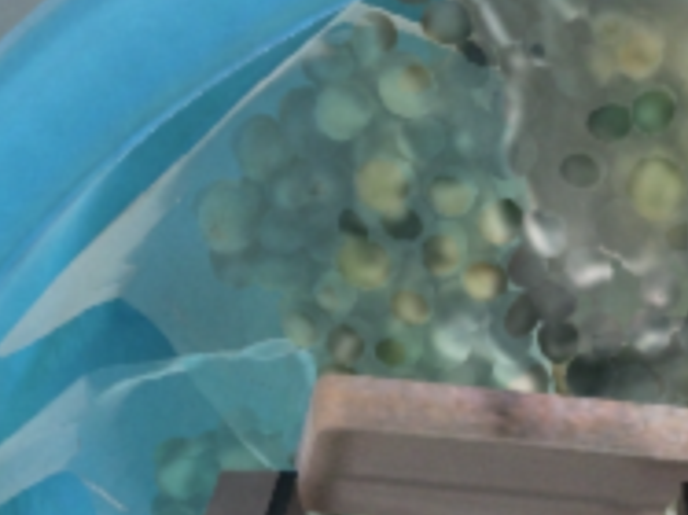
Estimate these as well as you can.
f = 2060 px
Seen from the camera, the grey-brown rectangular block located at <402, 446> lies at a depth of 0.169 m.
From where the picture was taken, the point at <572, 296> is about 0.254 m away.
The pea bag located at <384, 255> has a depth from the camera of 0.255 m.
The point at <193, 45> lies at roughly 0.192 m from the camera.
